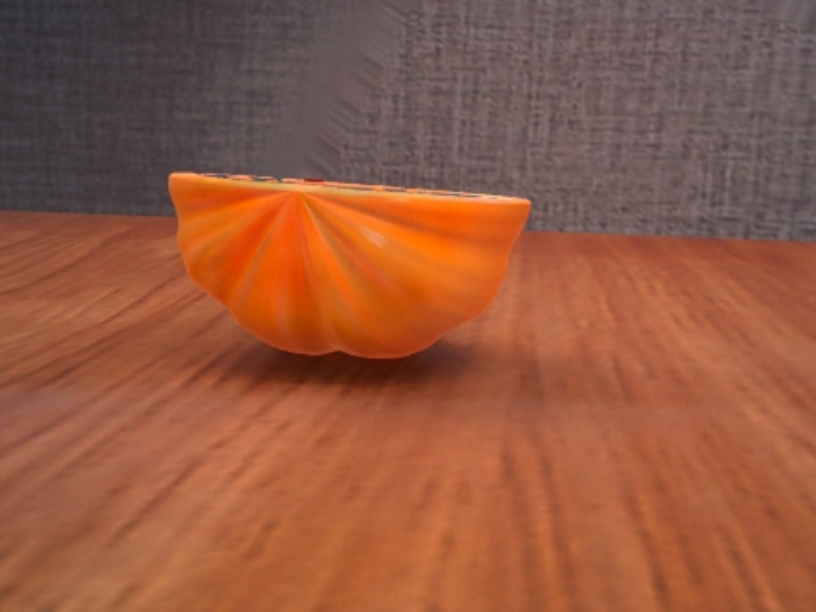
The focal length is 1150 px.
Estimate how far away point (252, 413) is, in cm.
17.0
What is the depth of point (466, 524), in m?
0.132
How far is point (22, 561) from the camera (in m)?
0.118
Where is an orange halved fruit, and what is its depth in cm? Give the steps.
Location: (269, 274)
Opposite edges: (182, 255), (501, 284)
Apparent size = sqrt((501 - 182)**2 + (284 - 255)**2) = 320 px
Physical size ~ 5.3 cm
Depth = focal length * physical size / apparent size = 1150 * 5.3 / 320 = 19.0 cm
